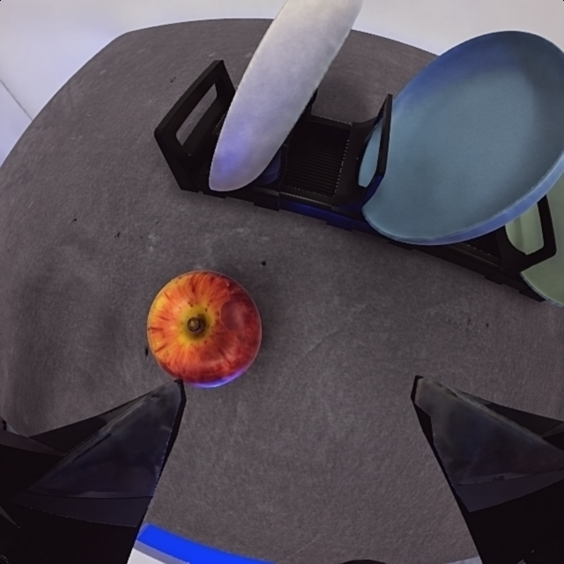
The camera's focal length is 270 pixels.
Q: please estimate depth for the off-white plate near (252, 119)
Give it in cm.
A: 9.6 centimetres.
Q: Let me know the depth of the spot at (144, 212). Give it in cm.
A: 23.5 centimetres.
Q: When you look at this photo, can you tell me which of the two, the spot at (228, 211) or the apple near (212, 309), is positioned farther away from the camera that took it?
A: The spot at (228, 211).
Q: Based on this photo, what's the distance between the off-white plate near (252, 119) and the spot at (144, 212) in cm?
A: 18.3 centimetres.
